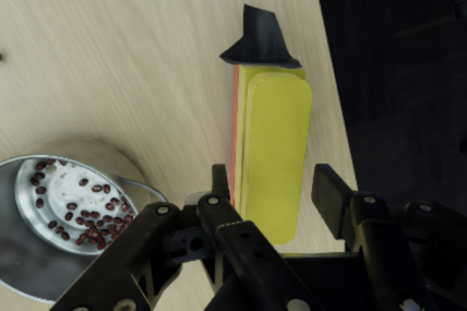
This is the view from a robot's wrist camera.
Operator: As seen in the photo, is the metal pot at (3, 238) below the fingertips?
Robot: Yes.
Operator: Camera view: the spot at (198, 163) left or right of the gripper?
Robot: Easy: left.
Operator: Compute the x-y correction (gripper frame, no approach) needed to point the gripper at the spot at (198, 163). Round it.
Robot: To center the spot at (198, 163) on the tool axis, the gripper moves 2 in to the left and 1 in down.
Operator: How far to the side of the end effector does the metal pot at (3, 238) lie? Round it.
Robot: From here, 7 in to the left.
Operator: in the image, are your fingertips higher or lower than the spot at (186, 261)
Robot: In the image, the fingertips appear higher than the spot at (186, 261).
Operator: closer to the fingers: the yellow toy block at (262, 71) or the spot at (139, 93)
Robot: The yellow toy block at (262, 71) is the closer one.
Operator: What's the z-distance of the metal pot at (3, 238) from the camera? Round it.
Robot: Roughly 10 in.
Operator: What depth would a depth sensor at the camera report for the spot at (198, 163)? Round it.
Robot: Around 10 in.
